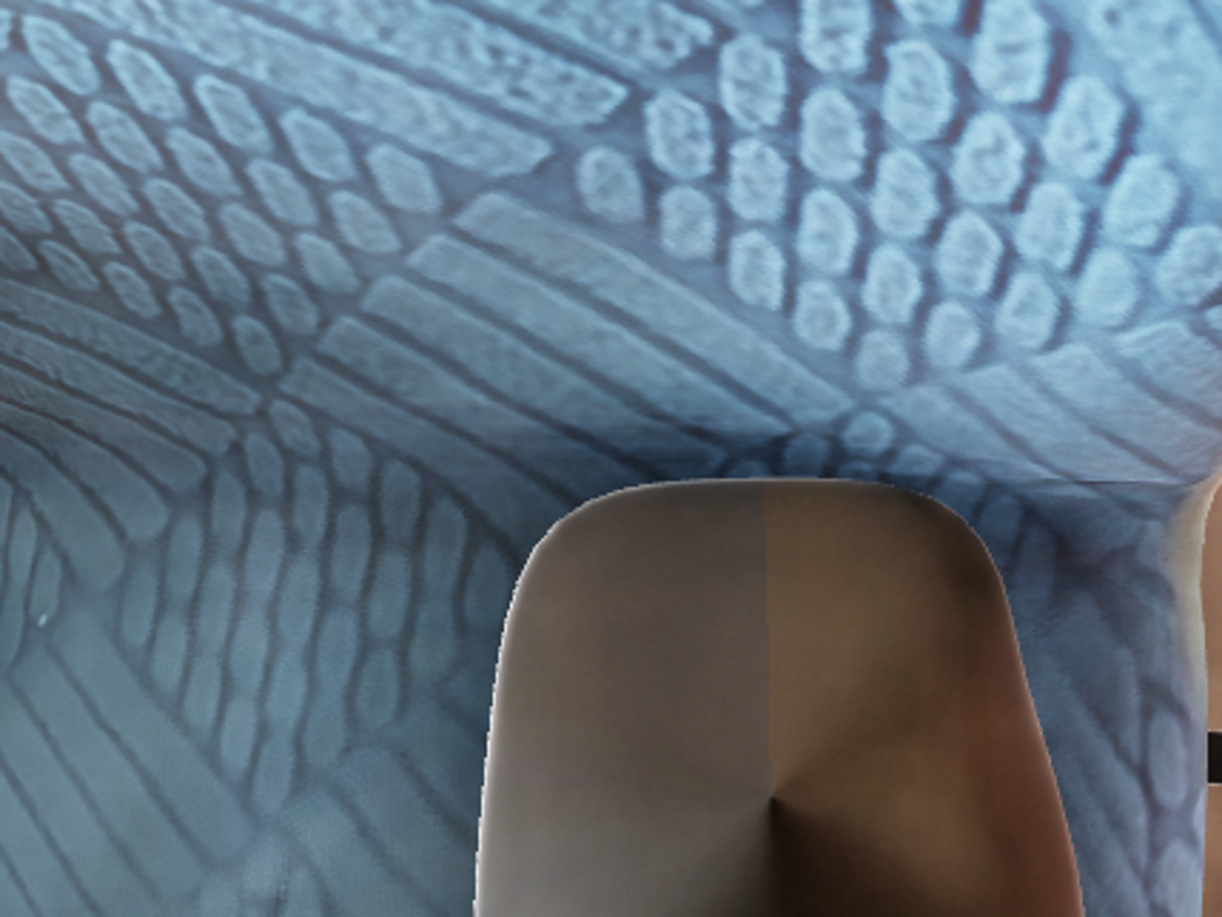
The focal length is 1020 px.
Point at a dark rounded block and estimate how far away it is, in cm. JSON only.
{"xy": [679, 727], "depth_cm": 12.1}
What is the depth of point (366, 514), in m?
0.171
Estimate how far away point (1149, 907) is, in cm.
15.6
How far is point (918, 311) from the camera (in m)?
0.121
